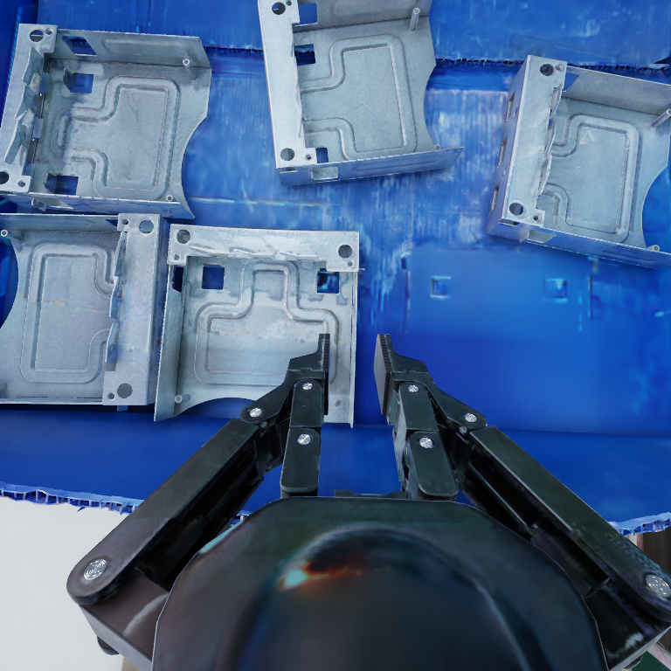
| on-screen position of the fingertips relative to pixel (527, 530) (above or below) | above |
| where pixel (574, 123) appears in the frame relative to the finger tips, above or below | above |
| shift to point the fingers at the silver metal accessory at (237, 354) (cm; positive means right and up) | -7.0, -2.0 |
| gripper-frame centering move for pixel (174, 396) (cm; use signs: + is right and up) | -10.7, -4.1 |
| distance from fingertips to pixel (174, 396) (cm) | 11.6 |
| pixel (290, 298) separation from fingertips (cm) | 6.3 |
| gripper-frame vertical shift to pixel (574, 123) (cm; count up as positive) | 11.1 |
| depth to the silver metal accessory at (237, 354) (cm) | 20.5 |
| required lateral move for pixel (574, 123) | right |
